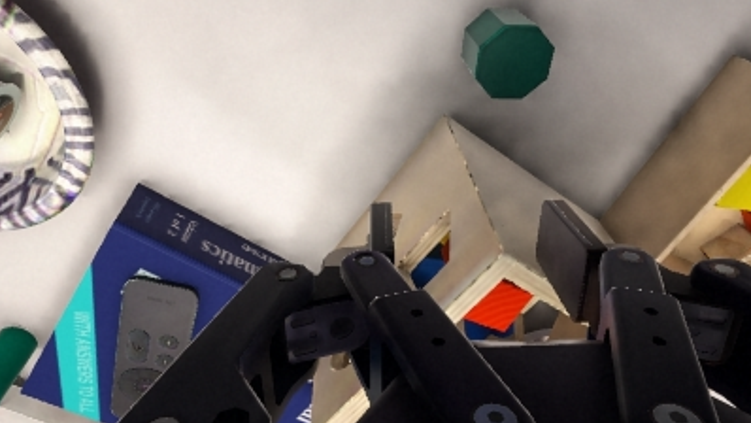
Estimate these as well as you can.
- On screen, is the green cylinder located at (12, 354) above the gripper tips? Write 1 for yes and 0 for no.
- 0
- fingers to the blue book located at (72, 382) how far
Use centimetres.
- 32.9 centimetres
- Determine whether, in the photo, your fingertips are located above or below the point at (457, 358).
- above
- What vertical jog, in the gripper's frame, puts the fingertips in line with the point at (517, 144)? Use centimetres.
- down: 2.0 centimetres
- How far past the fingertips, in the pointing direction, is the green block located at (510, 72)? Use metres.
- 0.113 metres
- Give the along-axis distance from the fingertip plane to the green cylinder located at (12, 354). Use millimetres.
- 144 millimetres
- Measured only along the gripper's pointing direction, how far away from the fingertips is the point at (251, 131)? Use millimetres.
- 153 millimetres
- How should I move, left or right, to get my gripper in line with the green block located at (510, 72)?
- right
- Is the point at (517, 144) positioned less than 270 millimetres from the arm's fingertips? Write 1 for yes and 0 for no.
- 1
